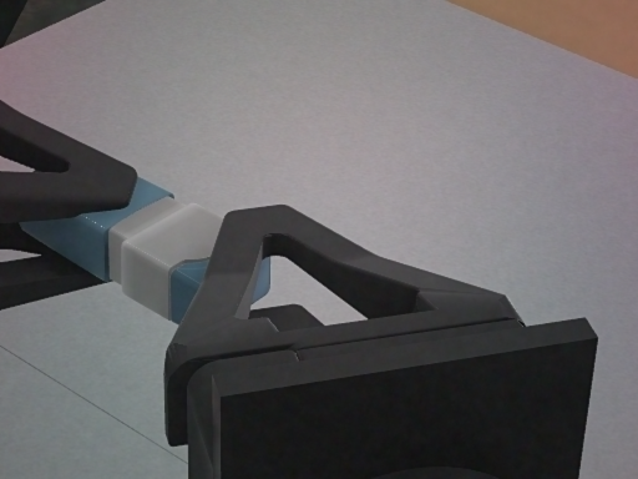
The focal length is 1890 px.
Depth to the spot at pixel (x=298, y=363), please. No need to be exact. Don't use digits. thirty-one centimetres
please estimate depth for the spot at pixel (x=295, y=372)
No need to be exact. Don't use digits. thirty-one centimetres
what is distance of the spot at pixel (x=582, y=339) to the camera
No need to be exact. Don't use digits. thirty-two centimetres
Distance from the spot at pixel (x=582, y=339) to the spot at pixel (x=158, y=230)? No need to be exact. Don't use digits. thirteen centimetres
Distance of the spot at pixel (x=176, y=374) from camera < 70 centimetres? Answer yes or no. yes
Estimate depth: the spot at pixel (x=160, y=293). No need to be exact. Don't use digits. forty-one centimetres
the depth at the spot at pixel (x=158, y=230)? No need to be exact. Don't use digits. forty-two centimetres
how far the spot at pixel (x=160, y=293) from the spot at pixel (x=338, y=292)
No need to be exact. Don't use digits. five centimetres
